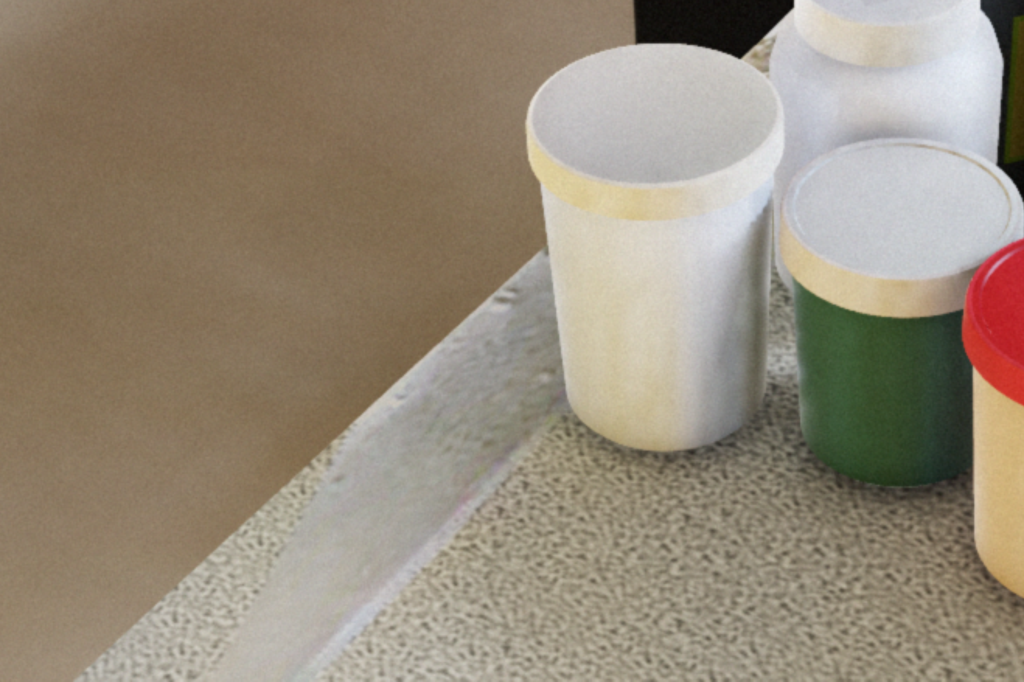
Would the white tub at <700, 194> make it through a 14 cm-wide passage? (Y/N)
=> Y.
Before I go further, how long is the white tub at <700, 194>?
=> I'd put the white tub at <700, 194> at 15.1 cm.
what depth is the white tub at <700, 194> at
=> The white tub at <700, 194> sits about 88.7 cm away.
